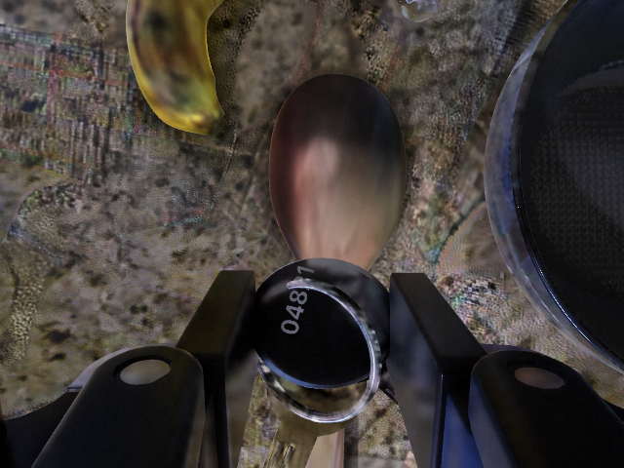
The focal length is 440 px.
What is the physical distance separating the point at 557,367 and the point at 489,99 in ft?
0.69

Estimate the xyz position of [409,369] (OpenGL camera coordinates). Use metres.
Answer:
(0.016, -0.022, -0.071)

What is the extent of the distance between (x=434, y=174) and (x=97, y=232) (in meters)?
0.17

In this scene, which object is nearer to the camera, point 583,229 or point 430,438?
point 430,438

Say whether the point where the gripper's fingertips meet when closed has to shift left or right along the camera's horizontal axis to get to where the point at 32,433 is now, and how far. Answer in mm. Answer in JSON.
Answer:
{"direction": "left", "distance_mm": 31}

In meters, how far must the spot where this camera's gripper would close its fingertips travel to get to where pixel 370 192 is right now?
0.12

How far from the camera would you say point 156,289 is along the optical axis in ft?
0.71

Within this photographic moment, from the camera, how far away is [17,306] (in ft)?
0.70

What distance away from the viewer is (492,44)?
227mm

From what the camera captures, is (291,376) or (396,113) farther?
(396,113)

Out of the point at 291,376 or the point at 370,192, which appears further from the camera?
the point at 370,192

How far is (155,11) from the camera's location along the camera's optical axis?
185 millimetres

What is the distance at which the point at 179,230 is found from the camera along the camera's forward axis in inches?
8.55

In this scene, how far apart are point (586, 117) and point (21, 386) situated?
31.2 cm

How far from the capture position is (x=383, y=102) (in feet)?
0.70

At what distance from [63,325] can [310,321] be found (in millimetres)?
177

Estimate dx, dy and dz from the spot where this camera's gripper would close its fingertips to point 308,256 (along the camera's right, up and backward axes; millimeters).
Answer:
(-4, 7, -114)

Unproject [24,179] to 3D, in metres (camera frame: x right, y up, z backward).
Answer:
(-0.141, 0.027, -0.214)

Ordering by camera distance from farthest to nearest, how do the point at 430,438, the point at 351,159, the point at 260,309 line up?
the point at 351,159 > the point at 260,309 > the point at 430,438

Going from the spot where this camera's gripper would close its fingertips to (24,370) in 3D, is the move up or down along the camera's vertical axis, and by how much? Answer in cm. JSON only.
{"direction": "down", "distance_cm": 4.9}

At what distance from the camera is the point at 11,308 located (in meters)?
0.21

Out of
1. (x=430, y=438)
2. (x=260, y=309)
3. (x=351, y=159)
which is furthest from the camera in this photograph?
(x=351, y=159)

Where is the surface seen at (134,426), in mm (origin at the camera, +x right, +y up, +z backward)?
(-15, -16, -36)

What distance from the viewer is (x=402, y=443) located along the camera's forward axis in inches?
8.63

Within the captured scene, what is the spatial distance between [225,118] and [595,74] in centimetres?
18.8

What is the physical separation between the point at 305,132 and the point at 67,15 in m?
0.13

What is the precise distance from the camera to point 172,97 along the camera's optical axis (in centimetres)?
19.5
